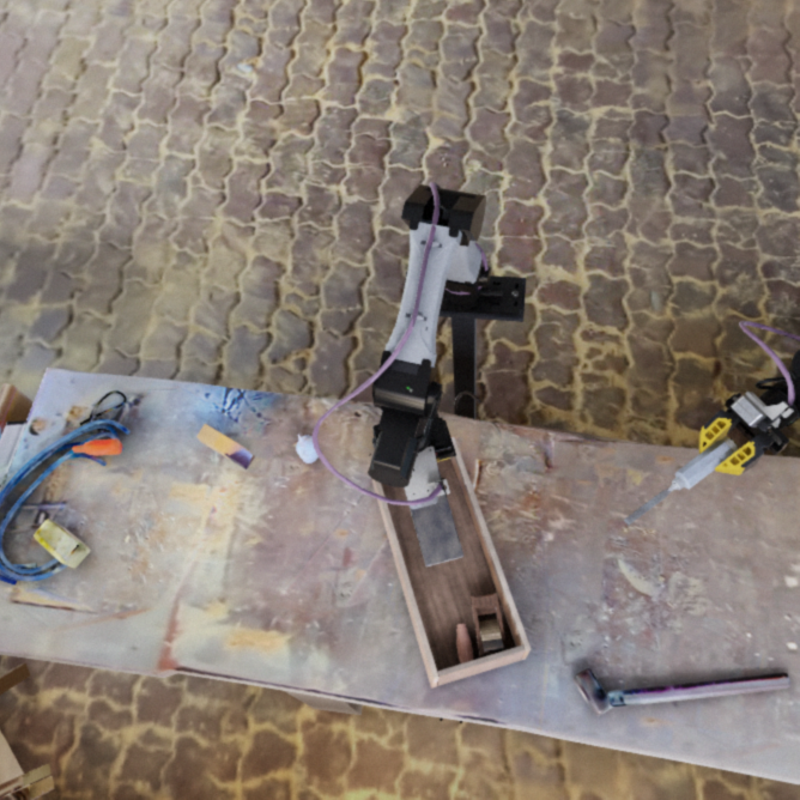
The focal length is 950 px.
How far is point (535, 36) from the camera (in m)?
2.876
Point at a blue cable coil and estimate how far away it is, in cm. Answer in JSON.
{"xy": [78, 550], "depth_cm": 151.3}
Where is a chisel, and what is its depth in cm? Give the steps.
Position in the image: (700, 472)
Opposite edges: (626, 522), (734, 441)
Span in the image = √((734 − 626)² + (522 − 441)²) = 135 px
Real span ≈ 20.2 cm
Distance = focal length × real span ÷ span in the image = 950 × 20.2 ÷ 135 = 142.1 cm
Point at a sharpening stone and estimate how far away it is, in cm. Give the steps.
Position in the image: (444, 544)
Opposite edges: (416, 536), (454, 525)
Span in the image = √((454 − 416)² + (536 − 525)²) = 40 px
Real span ≈ 5.8 cm
Distance = focal length × real span ÷ span in the image = 950 × 5.8 ÷ 40 = 137.8 cm
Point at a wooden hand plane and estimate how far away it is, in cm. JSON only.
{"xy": [492, 630], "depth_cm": 137.0}
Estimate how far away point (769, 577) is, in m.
1.402
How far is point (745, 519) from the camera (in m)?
1.443
